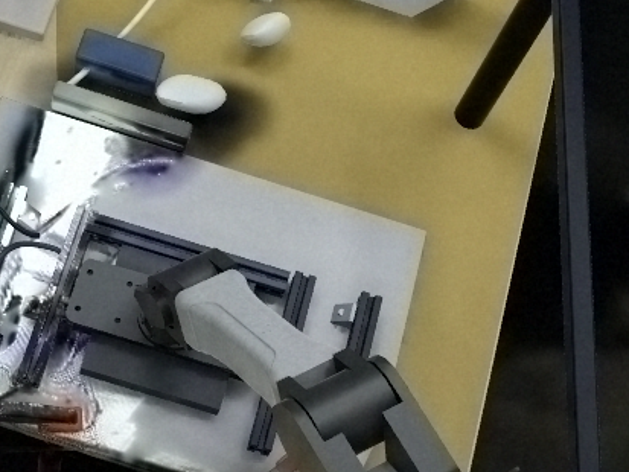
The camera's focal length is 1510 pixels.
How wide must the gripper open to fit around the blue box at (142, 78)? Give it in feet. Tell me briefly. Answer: 0.2 feet, roughly.
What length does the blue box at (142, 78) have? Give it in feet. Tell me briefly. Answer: Roughly 0.3 feet at its longest.
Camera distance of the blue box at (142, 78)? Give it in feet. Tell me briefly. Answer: 5.2 feet from the camera.
